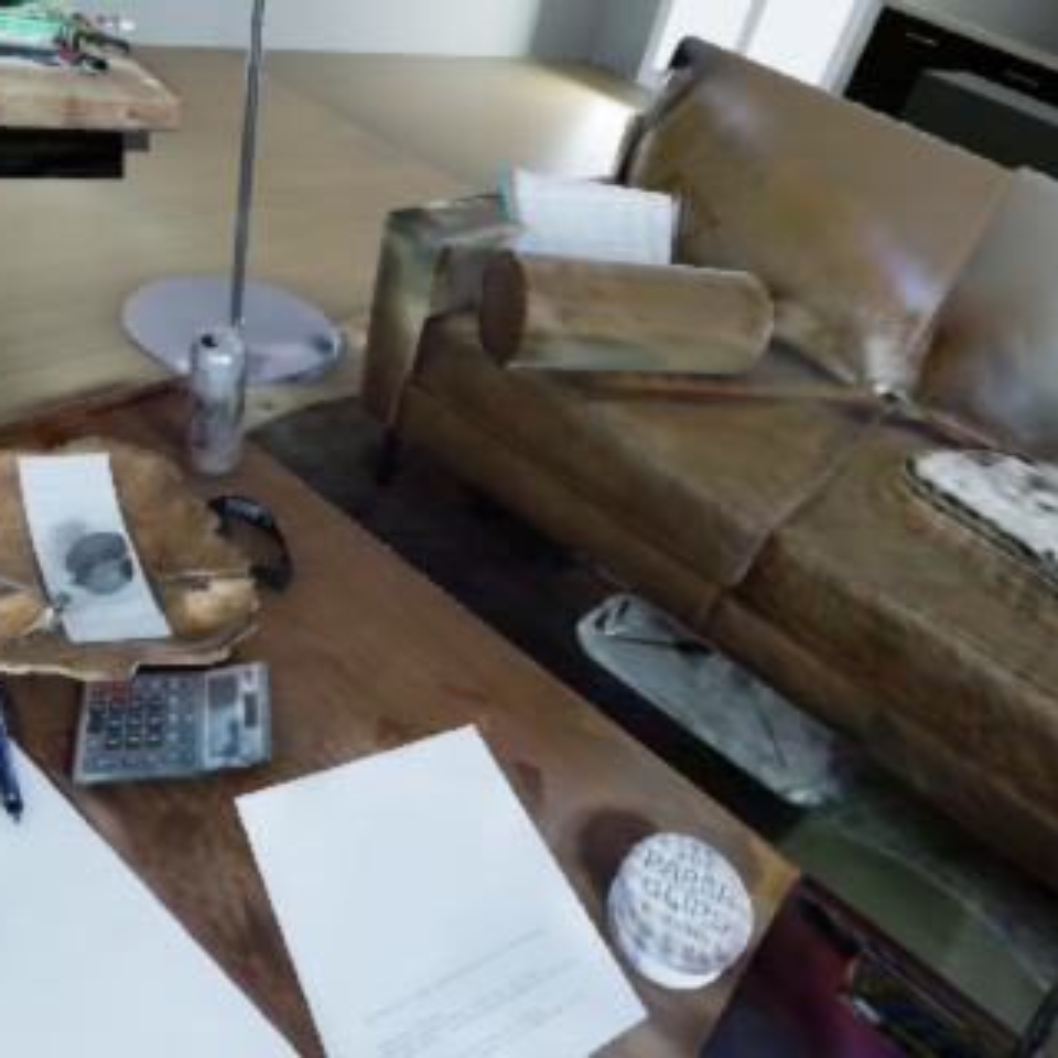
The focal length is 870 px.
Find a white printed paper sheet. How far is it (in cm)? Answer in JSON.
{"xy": [477, 894], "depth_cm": 67.3}
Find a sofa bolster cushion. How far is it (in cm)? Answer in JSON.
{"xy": [692, 338], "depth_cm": 136.5}
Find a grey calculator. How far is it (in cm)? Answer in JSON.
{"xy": [170, 729], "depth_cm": 69.3}
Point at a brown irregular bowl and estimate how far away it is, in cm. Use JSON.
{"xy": [180, 563], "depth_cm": 82.0}
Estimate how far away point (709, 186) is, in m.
1.617
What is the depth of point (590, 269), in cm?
127.7
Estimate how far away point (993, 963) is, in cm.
124.7
